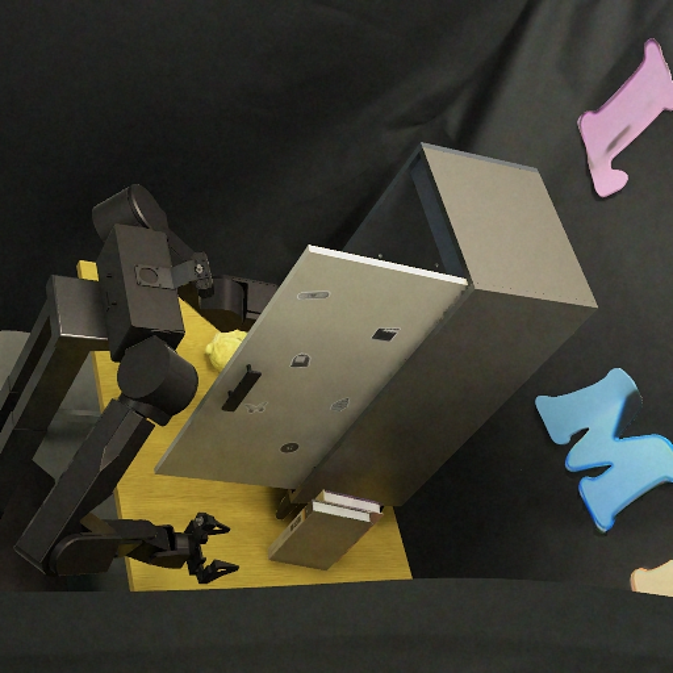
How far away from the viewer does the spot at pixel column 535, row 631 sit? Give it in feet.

6.0

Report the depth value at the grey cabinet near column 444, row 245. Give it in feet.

8.2

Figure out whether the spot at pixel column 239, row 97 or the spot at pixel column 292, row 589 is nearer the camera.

spot at pixel column 292, row 589

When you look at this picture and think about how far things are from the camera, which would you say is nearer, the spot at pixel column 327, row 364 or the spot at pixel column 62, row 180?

spot at pixel column 327, row 364

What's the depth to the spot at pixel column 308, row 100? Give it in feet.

11.3

